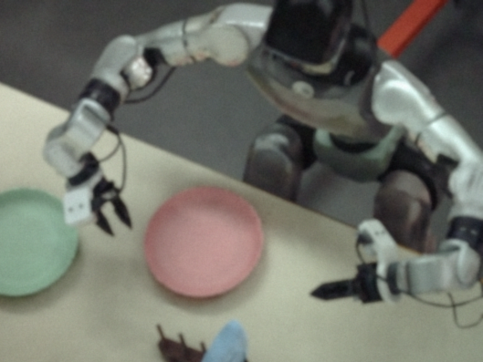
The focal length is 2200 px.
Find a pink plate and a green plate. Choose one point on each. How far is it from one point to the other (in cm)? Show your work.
Pink plate: pixel (203, 260), depth ≈ 354.2 cm
Green plate: pixel (22, 242), depth ≈ 360.0 cm
Gap across the image ≈ 29.8 cm
Depth gap = 360.0 − 354.2 = 5.8 cm
Total distance = √(gap across the image² + depth gap²) = √(29.8² + 5.8²) = 30.4 cm
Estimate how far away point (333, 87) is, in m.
3.315
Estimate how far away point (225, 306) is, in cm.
351.0
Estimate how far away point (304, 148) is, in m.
3.735
